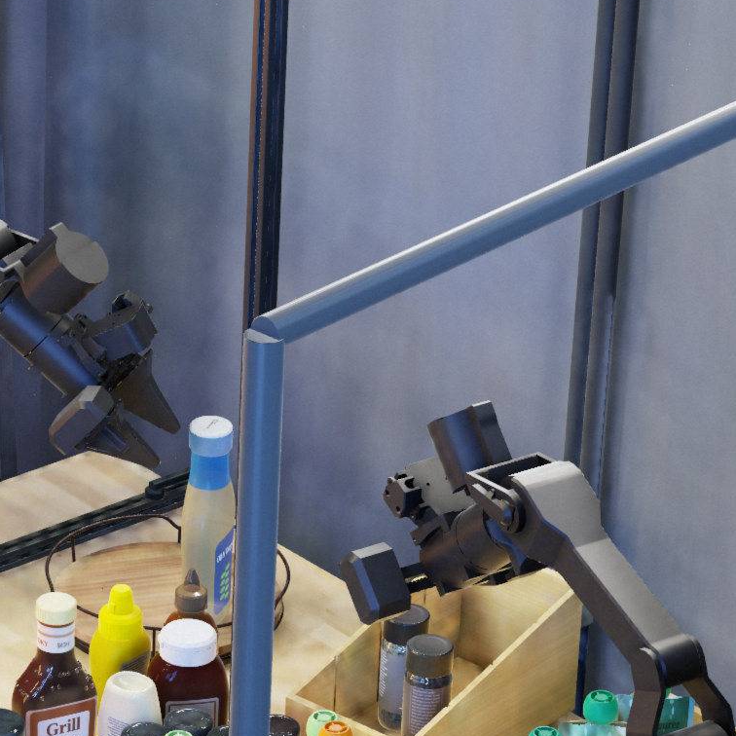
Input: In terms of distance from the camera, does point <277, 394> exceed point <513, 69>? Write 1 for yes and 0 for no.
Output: 0
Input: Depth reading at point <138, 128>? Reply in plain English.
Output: From where the picture was taken, point <138, 128> is about 5.13 m away.
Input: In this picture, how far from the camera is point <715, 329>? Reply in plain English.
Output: The camera depth at point <715, 329> is 4.61 m.
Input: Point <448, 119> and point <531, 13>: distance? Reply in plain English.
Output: The distance from point <448, 119> to point <531, 13> is 0.17 m.
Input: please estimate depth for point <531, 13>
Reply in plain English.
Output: From the lens, point <531, 13> is about 4.67 m away.
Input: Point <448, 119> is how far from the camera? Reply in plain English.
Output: In camera coordinates, point <448, 119> has a depth of 4.79 m.
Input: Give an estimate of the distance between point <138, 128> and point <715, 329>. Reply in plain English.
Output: The Euclidean distance from point <138, 128> to point <715, 329> measures 0.81 m.
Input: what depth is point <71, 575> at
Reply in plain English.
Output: Relative to the camera, point <71, 575> sits at a depth of 4.73 m.
